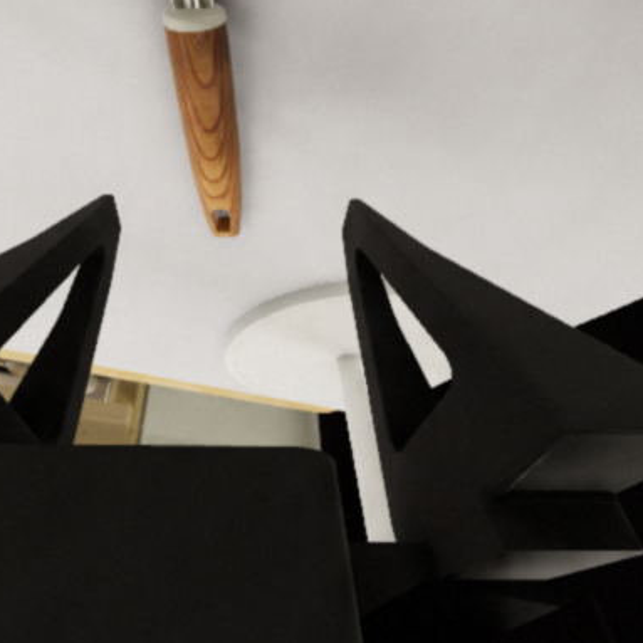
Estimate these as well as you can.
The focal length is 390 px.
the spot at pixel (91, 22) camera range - 10 cm
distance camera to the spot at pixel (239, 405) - 156 cm
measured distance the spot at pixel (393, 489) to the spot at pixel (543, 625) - 170 cm
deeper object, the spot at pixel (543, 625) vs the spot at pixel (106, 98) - the spot at pixel (543, 625)
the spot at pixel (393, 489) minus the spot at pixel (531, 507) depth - 4 cm
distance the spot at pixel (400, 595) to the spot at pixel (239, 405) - 153 cm
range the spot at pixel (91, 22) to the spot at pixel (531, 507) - 17 cm
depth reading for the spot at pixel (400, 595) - 9 cm
